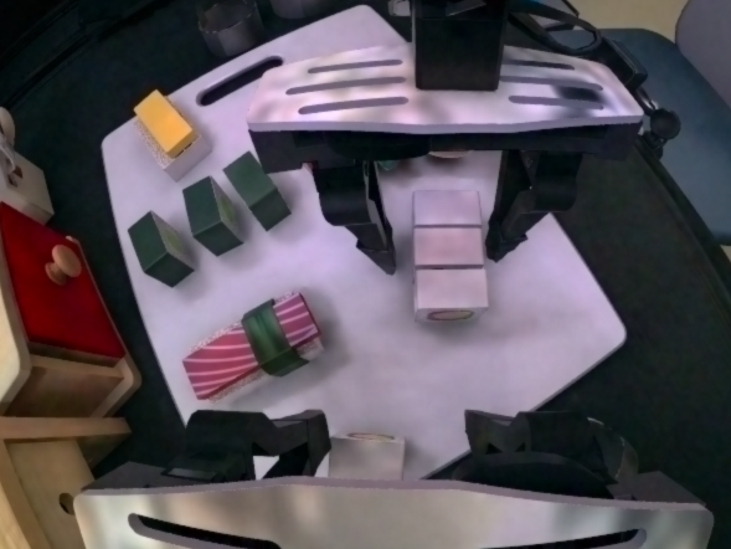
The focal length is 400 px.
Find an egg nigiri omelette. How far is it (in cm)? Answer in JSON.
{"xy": [180, 132], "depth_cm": 22.4}
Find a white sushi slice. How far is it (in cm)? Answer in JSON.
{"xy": [456, 293], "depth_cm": 20.1}
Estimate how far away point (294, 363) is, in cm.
21.0
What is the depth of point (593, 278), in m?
0.24
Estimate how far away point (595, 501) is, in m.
0.07
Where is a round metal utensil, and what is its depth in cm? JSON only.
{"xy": [297, 10], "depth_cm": 28.6}
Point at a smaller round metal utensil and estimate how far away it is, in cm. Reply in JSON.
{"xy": [237, 42], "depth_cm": 27.5}
